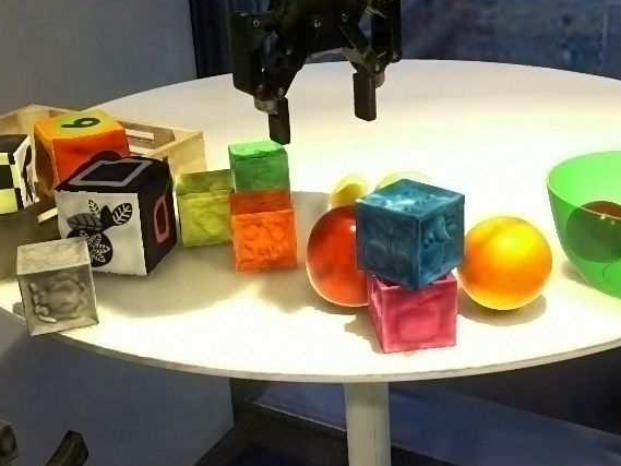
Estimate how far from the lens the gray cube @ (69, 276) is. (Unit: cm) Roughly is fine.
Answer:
About 66 cm from the camera.
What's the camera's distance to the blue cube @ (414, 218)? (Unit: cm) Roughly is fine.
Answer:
Maybe 57 cm.
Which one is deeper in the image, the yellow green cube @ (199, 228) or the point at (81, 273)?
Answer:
The yellow green cube @ (199, 228) is further away.
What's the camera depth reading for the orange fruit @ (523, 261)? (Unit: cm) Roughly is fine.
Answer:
62 cm from the camera.
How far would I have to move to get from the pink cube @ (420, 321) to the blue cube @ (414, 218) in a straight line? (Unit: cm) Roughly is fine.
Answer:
Best guess: 8 cm.
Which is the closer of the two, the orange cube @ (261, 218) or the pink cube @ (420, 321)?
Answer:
The pink cube is in front.
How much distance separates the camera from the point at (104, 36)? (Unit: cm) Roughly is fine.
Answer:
It's about 165 cm away.
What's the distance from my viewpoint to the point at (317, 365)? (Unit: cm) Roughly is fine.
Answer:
Maybe 61 cm.
